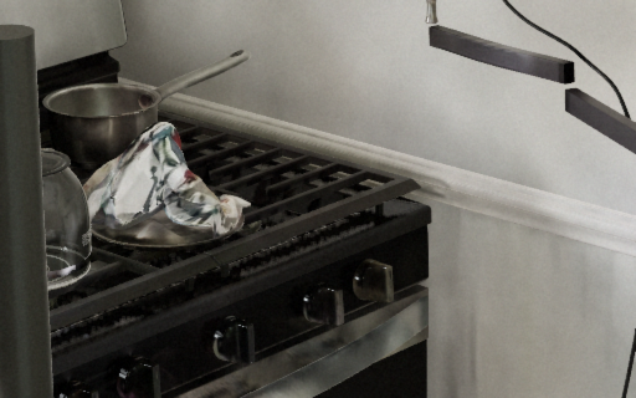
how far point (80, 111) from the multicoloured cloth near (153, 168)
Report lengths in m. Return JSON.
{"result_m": 0.4}

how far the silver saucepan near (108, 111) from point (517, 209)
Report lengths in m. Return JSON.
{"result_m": 0.6}

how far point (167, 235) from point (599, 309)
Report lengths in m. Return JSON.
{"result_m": 0.6}

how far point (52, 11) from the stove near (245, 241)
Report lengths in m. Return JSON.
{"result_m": 0.6}

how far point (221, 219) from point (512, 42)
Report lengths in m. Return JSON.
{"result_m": 0.5}

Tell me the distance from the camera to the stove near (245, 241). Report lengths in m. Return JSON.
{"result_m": 3.0}

